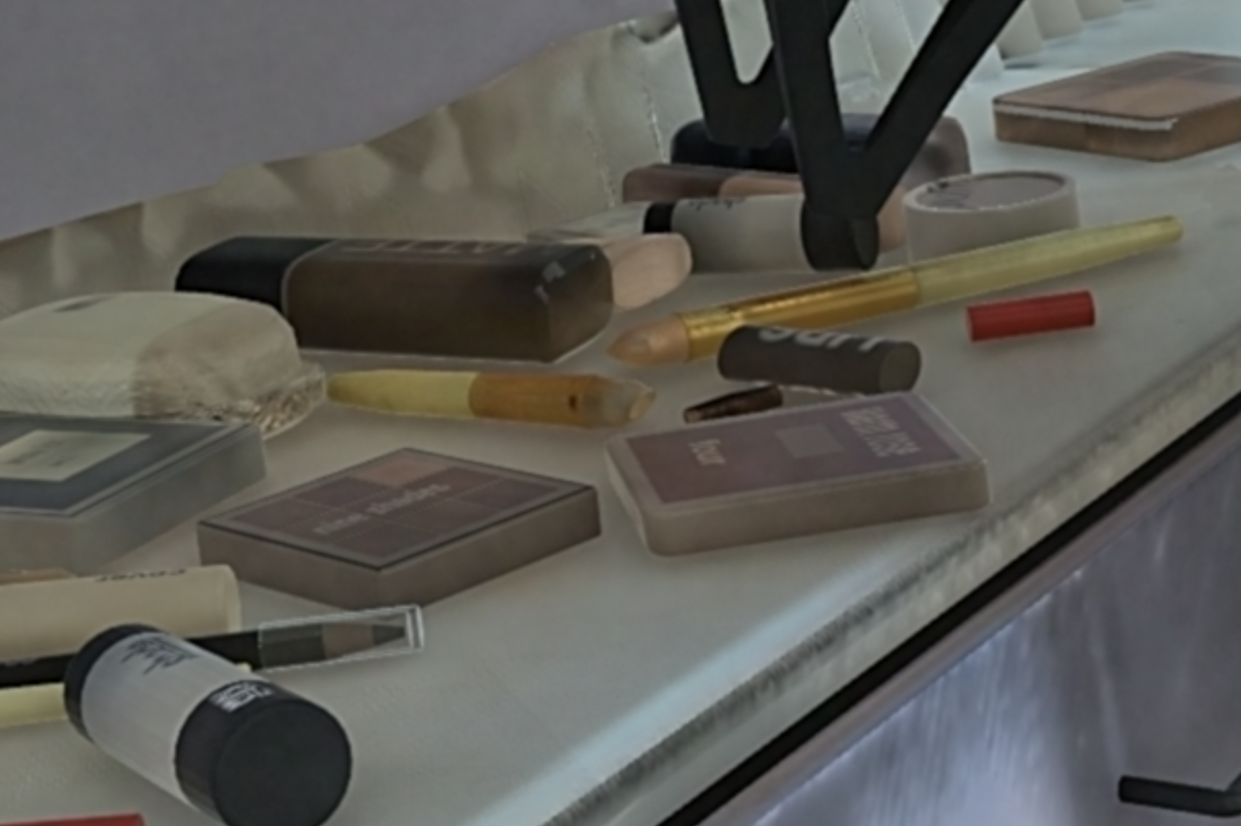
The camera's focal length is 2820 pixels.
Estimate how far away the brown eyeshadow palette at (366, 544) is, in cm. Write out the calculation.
Actual size ≈ 6.6 cm
Opposite edges: (252, 585), (554, 477)
Apparent size = √((554 - 252)² + (585 - 477)²) = 321 px
Distance = focal length × actual size / apparent size = 2820 × 6.6 / 321 = 58.0 cm
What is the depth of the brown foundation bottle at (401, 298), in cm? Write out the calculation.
Actual size ≈ 9.1 cm
Opposite edges: (281, 296), (613, 304)
Apparent size = √((613 - 281)² + (304 - 296)²) = 332 px
Distance = focal length × actual size / apparent size = 2820 × 9.1 / 332 = 77.3 cm
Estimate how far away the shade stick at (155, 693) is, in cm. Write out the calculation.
Actual size ≈ 2.2 cm
Opposite edges: (117, 758), (186, 643)
Apparent size = √((186 - 117)² + (758 - 643)²) = 134 px
Distance = focal length × actual size / apparent size = 2820 × 2.2 / 134 = 46.3 cm
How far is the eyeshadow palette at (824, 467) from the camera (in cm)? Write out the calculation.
Actual size ≈ 7.2 cm
Opposite edges: (620, 499), (971, 445)
Apparent size = √((971 - 620)² + (499 - 445)²) = 355 px
Distance = focal length × actual size / apparent size = 2820 × 7.2 / 355 = 57.2 cm
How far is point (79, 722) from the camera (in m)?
0.491
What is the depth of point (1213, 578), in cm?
62.2
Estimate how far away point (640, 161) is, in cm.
87.9
